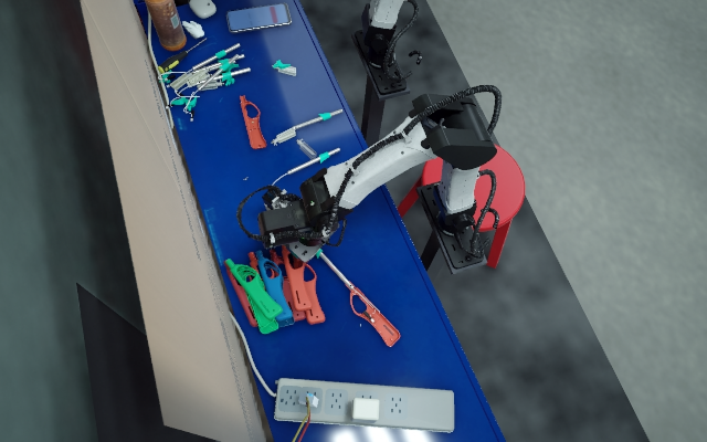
### the smartphone at <253, 16> or the power strip at <337, 402> nearer to camera
The power strip.

### Has the orange-red shell at <317, 312> got more than 210 cm of space between it and the camera? Answer yes or no.
No.

### Checking: how far is point <72, 283> from my camera right now?
107.7 cm.

### depth from camera for point <668, 239>
205.1 cm.

### Work out how far point <51, 381> is from the camera's viewpoint.
86.3 cm.

### Can you tell how far point <520, 69> is from the camera?
234.5 cm.

### depth check: point <251, 41> vs point <310, 243>, which is farther
Point <251, 41>.

### what's the real distance the smartphone at <253, 16> to the power strip at <337, 402>
96.2 cm.

